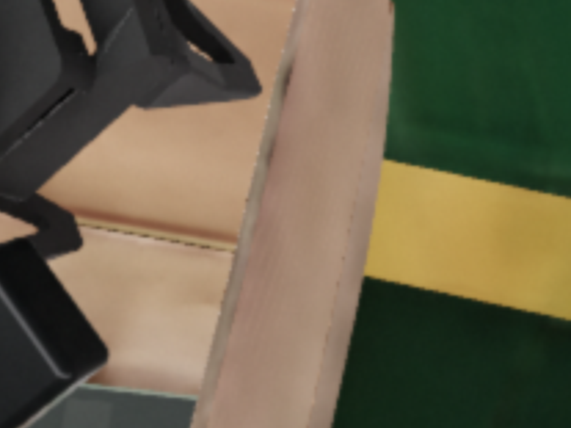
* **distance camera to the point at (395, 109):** 119.6 cm
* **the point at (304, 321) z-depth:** 68.2 cm
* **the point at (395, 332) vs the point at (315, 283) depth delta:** 40.6 cm
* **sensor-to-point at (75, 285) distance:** 109.5 cm
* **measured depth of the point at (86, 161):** 105.6 cm
